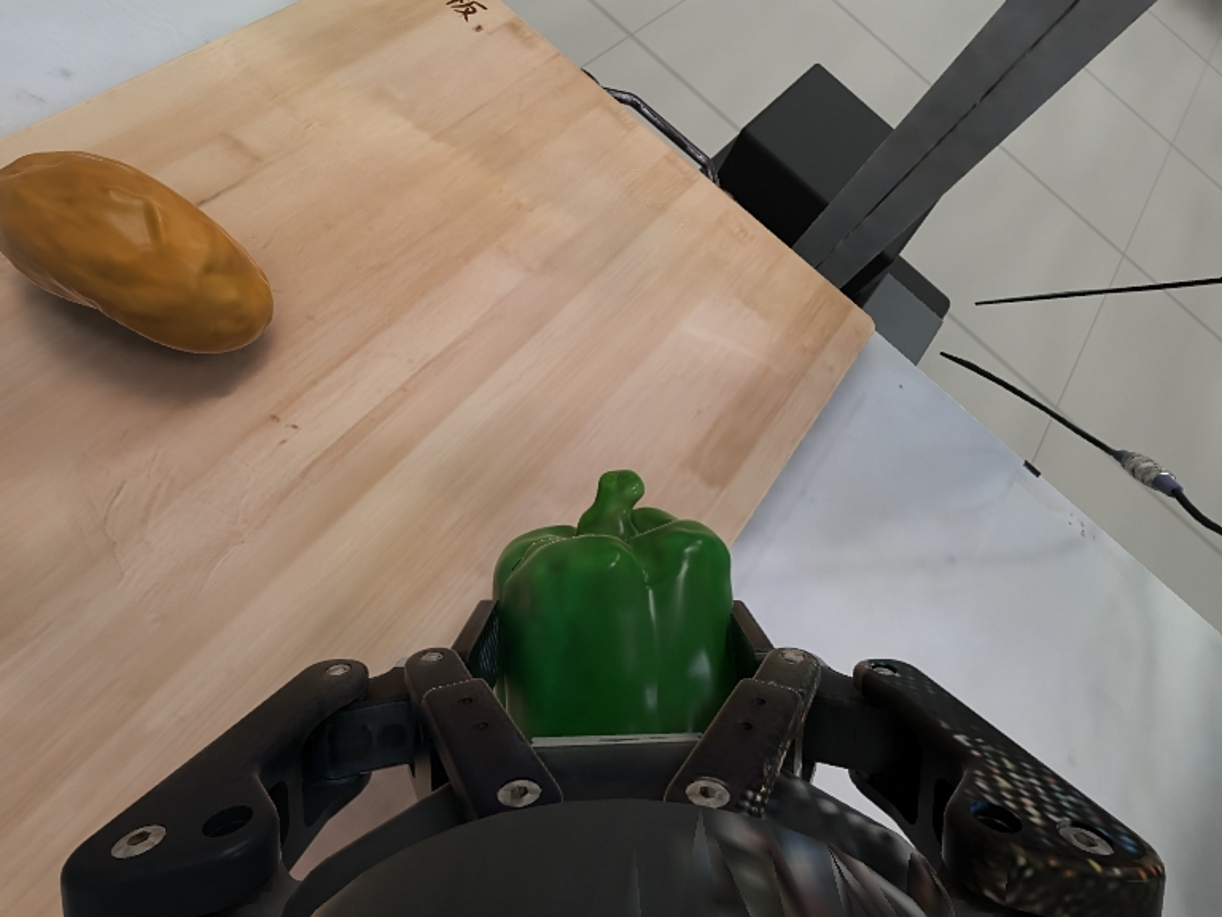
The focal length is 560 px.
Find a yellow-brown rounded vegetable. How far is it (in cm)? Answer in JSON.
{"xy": [182, 288], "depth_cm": 19.0}
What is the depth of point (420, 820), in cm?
8.2
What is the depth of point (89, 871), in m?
0.070
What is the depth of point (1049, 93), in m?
0.447
